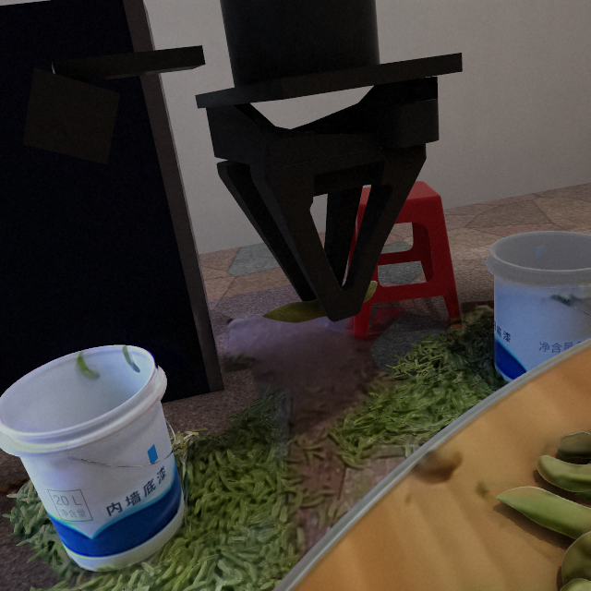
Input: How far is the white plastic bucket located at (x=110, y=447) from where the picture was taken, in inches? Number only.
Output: 38.2
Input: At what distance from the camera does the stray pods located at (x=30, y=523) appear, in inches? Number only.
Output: 48.0
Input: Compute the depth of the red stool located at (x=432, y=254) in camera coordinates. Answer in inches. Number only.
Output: 68.3
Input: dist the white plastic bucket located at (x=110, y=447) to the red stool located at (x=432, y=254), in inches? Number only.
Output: 46.4
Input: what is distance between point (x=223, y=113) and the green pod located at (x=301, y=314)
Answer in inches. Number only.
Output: 3.6
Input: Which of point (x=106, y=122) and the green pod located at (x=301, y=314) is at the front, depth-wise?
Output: point (x=106, y=122)
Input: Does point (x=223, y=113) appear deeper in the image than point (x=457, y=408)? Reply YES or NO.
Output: NO
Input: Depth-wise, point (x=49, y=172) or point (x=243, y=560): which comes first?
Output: point (x=243, y=560)
